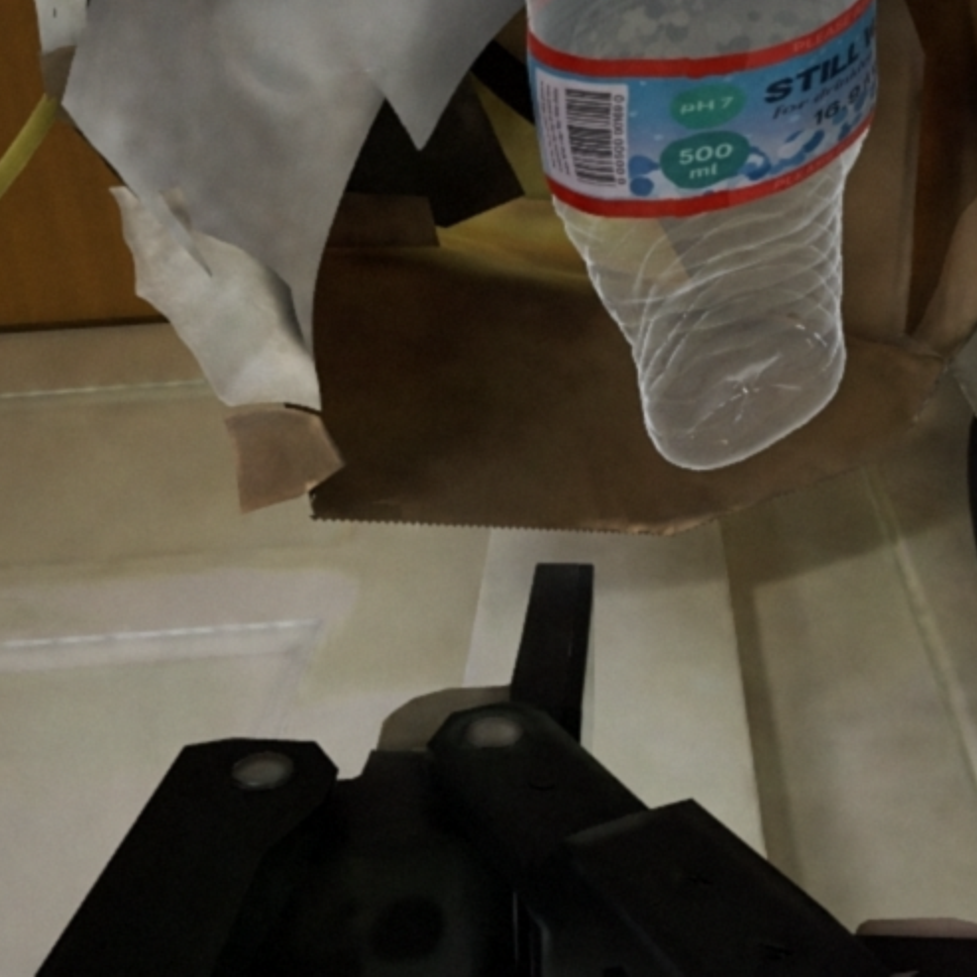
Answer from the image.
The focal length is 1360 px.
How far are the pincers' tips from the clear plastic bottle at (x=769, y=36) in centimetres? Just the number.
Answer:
14.8
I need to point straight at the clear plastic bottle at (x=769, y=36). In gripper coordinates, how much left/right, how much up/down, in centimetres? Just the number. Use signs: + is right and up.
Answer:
[-0.2, 6.6]
